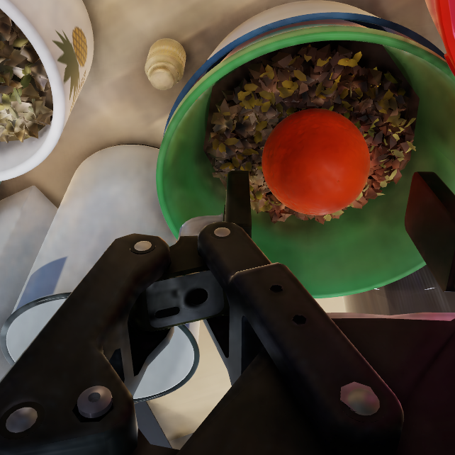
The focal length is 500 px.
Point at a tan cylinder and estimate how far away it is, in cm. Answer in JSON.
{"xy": [165, 52], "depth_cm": 19.8}
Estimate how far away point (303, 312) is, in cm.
8.8
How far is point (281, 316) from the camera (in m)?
0.087
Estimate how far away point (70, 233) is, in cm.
19.3
